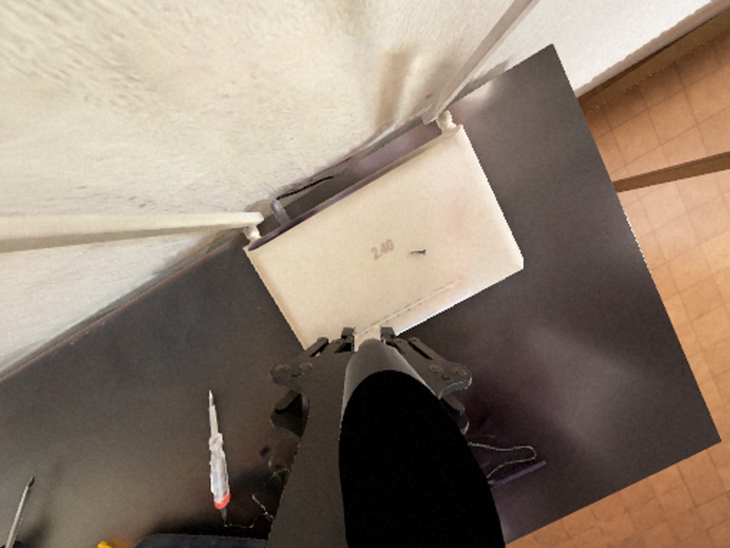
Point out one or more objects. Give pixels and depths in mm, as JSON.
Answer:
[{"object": "clear tester screwdriver", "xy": [223, 482], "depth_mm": 237}, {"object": "white router", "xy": [400, 289], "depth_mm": 186}, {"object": "blue handled screwdriver", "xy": [12, 535], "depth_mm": 239}]

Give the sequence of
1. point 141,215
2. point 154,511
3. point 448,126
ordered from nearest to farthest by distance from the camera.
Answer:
point 141,215 < point 448,126 < point 154,511

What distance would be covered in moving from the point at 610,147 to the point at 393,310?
1.338m

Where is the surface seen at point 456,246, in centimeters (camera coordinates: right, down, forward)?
(7.4, -2.3, 18.2)

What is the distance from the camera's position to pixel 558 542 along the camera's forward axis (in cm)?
115.5

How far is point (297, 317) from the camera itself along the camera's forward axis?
0.188 meters

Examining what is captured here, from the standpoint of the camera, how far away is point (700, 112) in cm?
90.5

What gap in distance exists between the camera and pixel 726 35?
2.856 feet

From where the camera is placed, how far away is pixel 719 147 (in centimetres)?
92.2

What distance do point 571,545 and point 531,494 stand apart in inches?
66.82

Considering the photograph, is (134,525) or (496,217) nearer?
(496,217)

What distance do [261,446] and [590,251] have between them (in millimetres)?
394

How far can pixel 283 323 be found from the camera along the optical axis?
8.90 inches

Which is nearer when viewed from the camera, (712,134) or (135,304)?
(135,304)

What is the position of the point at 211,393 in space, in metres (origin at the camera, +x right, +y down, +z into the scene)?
(-0.158, 0.122, 0.229)

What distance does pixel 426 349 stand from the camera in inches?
5.12

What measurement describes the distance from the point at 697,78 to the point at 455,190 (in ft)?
5.247

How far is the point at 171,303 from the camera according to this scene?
222 mm
